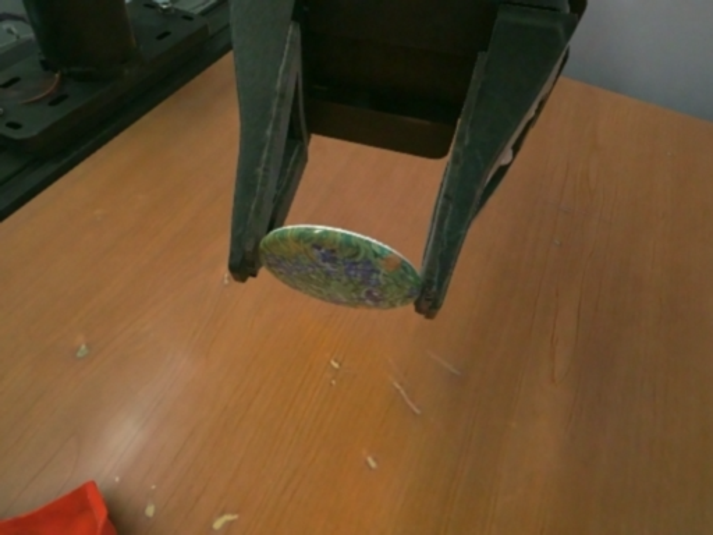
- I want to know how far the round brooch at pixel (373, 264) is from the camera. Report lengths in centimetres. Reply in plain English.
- Measured from the camera, the round brooch at pixel (373, 264) is 12.7cm away.
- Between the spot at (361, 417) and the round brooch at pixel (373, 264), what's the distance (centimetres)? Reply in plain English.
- The straight-line distance between the spot at (361, 417) and the round brooch at pixel (373, 264) is 15.7cm.
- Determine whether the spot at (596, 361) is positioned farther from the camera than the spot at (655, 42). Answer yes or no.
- no
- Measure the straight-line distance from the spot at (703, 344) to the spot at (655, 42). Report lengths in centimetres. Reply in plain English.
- In the real scene, the spot at (703, 344) and the spot at (655, 42) are separated by 34.4cm, point to point.
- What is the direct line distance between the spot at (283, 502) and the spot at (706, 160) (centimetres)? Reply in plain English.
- The segment joining the spot at (283, 502) and the spot at (706, 160) has a length of 41.8cm.
